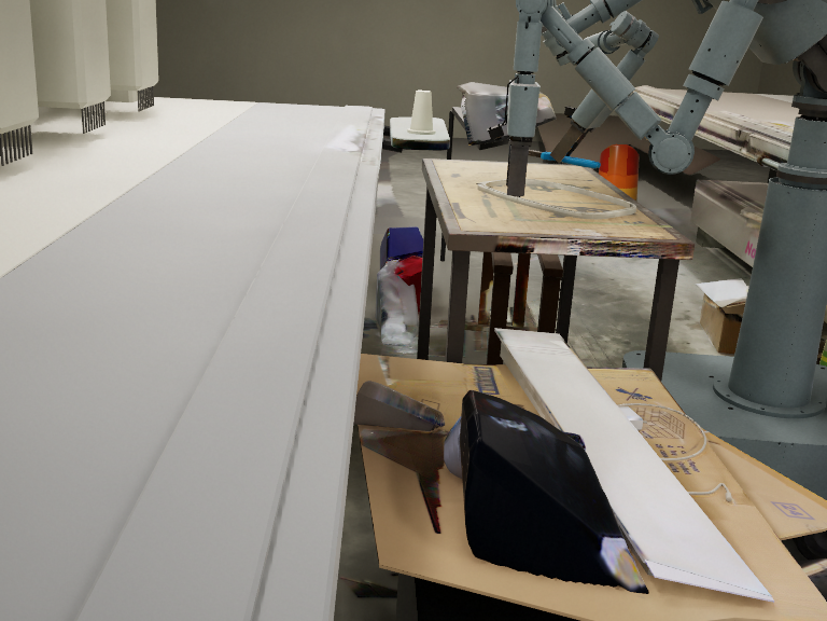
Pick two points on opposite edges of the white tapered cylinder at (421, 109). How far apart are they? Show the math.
Real size ≈ 12.5 cm
Opposite edges: (421, 90), (421, 134)
Apparent size = 134 − 90 = 44 px
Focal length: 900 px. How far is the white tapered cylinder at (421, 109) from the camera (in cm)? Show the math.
Distance = focal length × real size / apparent size = 900 × 12.5 / 44 = 255.7 cm
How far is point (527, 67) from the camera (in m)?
1.516
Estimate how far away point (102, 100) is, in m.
2.092
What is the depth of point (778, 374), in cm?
201.0
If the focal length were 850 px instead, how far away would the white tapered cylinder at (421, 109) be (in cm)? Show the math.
Distance = focal length × real size / apparent size = 850 × 12.5 / 44 = 241.5 cm
